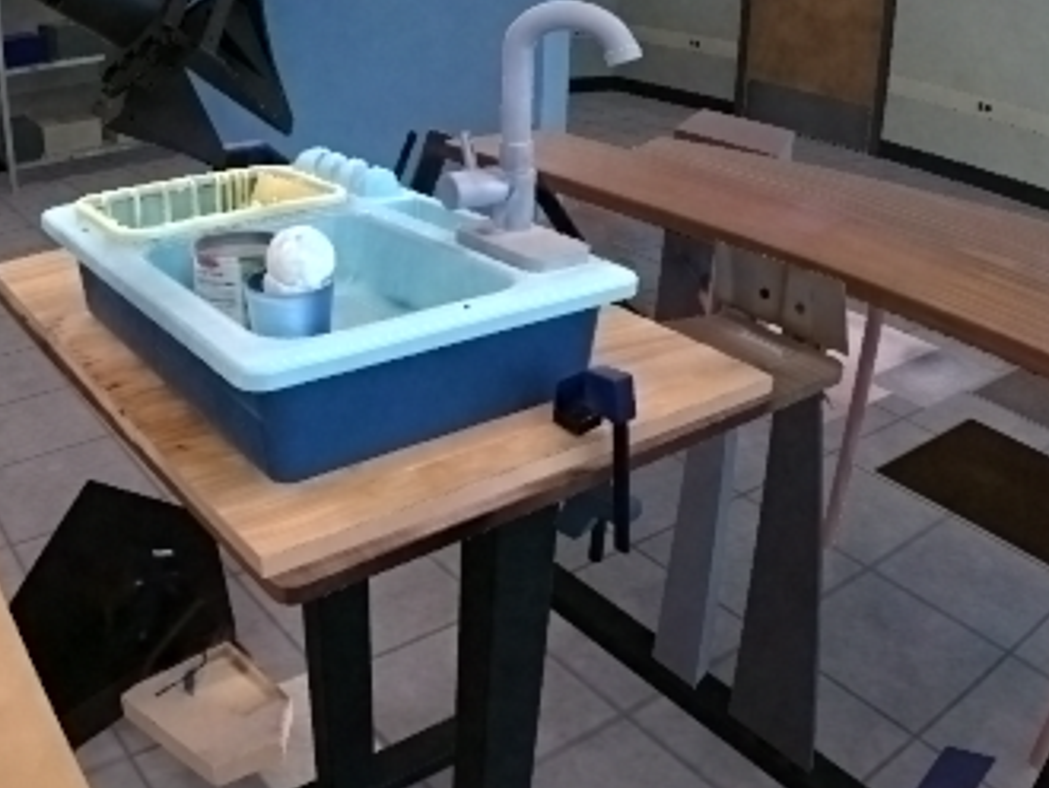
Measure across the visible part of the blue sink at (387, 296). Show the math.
Real size ≈ 30.9 cm
Edges: (133, 354), (587, 251)
Apparent size = √((587 − 133)² + (354 − 251)²) = 466 px
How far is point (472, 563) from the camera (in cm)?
75.3
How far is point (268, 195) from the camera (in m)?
0.815
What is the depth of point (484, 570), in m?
0.741
